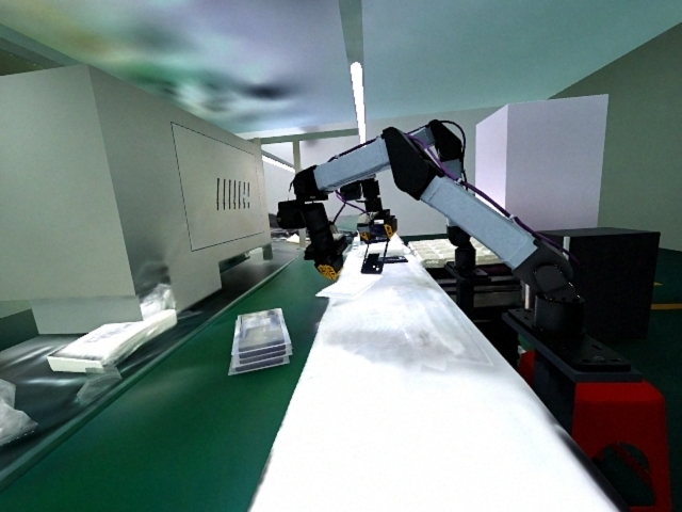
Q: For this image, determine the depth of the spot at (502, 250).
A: 46.3 centimeters.
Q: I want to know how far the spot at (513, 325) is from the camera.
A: 53.4 centimeters.
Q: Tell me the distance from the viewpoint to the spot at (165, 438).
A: 32.8 centimeters.
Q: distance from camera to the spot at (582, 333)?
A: 43.8 centimeters.
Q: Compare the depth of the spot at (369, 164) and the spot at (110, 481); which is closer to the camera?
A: The spot at (110, 481).
